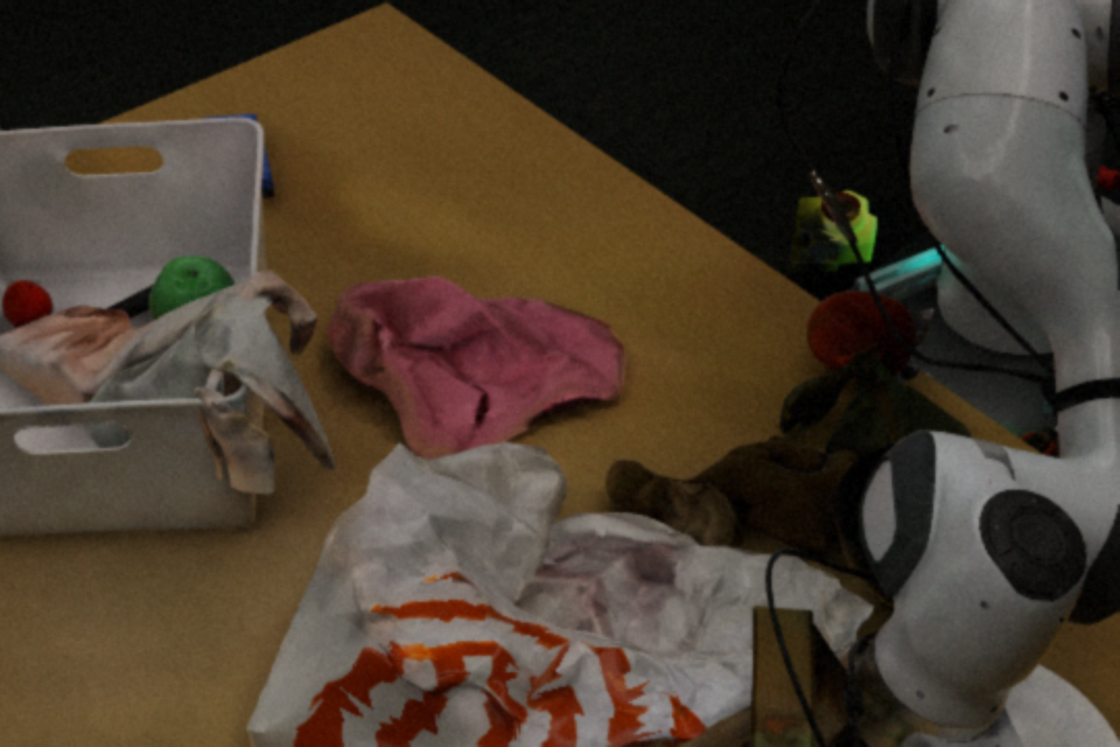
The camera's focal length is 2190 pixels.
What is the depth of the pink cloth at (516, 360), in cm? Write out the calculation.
Real span ≈ 24.2 cm
Edges: (352, 374), (624, 352)
Span in pixels = √((624 - 352)² + (374 - 352)²) = 273 px
Depth = focal length × real span / span in pixels = 2190 × 24.2 / 273 = 194.1 cm
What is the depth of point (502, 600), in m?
1.60
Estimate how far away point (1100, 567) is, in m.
1.34
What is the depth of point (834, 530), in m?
1.73
